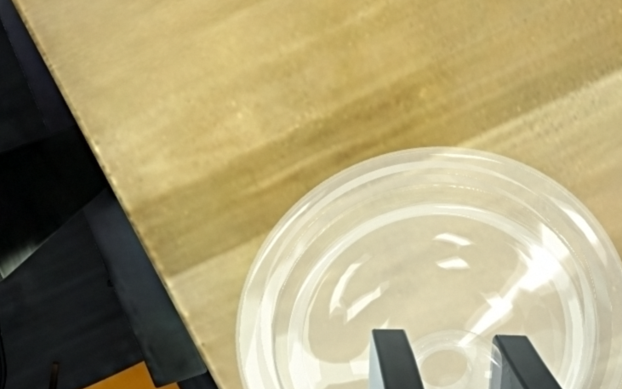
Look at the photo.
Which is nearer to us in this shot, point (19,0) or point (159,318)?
The nearer one is point (19,0).
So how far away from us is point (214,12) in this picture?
Estimated at 23.7 cm.
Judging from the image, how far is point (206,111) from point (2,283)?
Close to 90.5 cm.
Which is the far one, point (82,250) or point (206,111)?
My answer is point (82,250).
